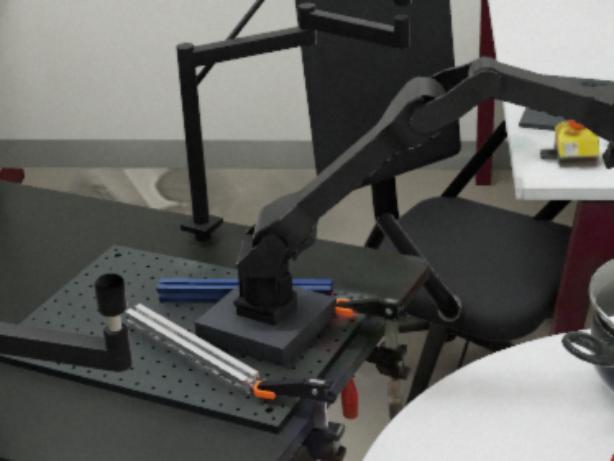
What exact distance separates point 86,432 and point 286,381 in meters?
0.259

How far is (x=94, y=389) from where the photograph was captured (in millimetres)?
1610

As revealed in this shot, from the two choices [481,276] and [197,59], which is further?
[481,276]

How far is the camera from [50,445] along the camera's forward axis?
1.517 m

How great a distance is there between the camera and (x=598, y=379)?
1.679 meters

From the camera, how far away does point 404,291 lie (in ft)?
5.745

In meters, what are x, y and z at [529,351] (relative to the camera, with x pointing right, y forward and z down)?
(0.322, 1.745, 0.176)

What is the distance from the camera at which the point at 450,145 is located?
2723 millimetres

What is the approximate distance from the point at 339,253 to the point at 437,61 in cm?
90.9

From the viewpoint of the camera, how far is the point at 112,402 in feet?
5.188

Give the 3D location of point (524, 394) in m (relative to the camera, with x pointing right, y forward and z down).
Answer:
(0.299, 1.657, 0.226)

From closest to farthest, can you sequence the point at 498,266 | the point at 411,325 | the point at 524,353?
the point at 524,353, the point at 498,266, the point at 411,325

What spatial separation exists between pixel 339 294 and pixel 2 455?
1.678 feet

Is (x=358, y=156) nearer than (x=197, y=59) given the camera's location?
Yes

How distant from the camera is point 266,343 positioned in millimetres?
1590

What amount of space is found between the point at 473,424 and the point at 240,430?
320 mm

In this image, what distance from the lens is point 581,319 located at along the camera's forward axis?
235.1 cm

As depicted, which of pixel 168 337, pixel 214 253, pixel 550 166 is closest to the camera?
pixel 168 337

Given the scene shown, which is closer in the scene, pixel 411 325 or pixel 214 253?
pixel 214 253

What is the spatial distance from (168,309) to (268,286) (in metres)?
0.198

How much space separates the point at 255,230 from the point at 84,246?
0.460 metres

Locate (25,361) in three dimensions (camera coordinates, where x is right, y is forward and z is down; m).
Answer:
(-0.380, 1.657, 0.177)

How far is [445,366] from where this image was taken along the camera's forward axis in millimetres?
2999
